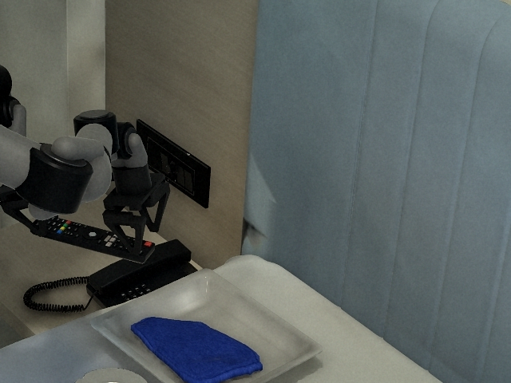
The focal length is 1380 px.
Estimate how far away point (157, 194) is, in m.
2.20
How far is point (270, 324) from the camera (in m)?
2.15
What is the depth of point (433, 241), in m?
2.03
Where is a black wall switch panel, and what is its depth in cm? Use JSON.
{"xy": [202, 192], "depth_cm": 257.0}
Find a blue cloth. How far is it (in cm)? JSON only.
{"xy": [223, 353], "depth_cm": 210.2}
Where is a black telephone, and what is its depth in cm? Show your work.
Location: (112, 279)
Opposite edges: (90, 284), (186, 247)
Size in the image = √((186 - 90)² + (284 - 247)²) = 103 px
Real size ≈ 19.6 cm
Depth = focal length · real size / size in the image = 1380 · 19.6 / 103 = 262.6 cm
